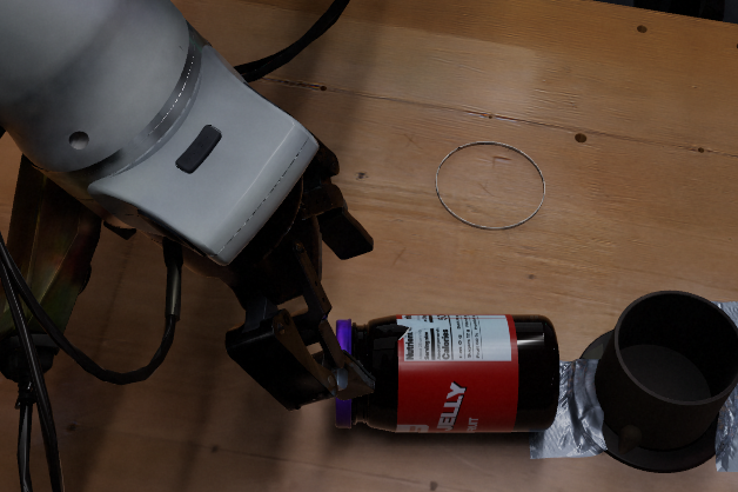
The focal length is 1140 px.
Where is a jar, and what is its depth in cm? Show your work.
Pixel: (445, 374)
Endpoints: (455, 314), (455, 431)
Size in the image = 431 - 314 = 117 px
Real size ≈ 7.0 cm
Depth = focal length · real size / size in the image = 1140 · 7.0 / 117 = 68.2 cm
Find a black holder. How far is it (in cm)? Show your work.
Pixel: (671, 419)
Endpoints: (627, 465), (686, 291)
Size in the image = √((686 - 627)² + (465 - 291)²) = 184 px
Real size ≈ 11.3 cm
Depth = focal length · real size / size in the image = 1140 · 11.3 / 184 = 70.0 cm
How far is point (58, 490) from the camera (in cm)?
41.3
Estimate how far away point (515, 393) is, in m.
0.664
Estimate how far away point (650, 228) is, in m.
0.812
